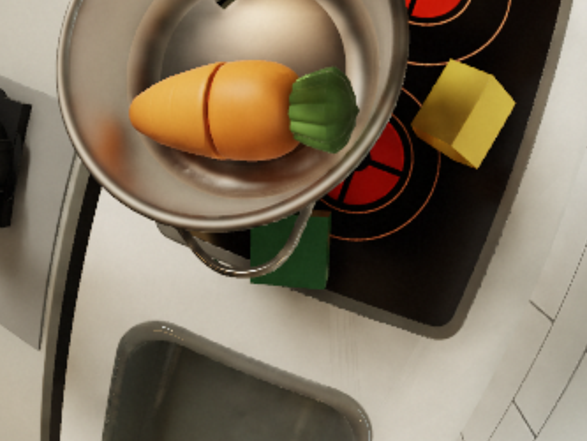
[INFO] depth of the orange carrot near <184, 115>: 14.3 cm
[INFO] depth of the spot at pixel <185, 44>: 17.6 cm
[INFO] depth of the yellow block near <457, 97>: 18.5 cm
[INFO] depth of the spot at pixel <506, 253>: 22.6 cm
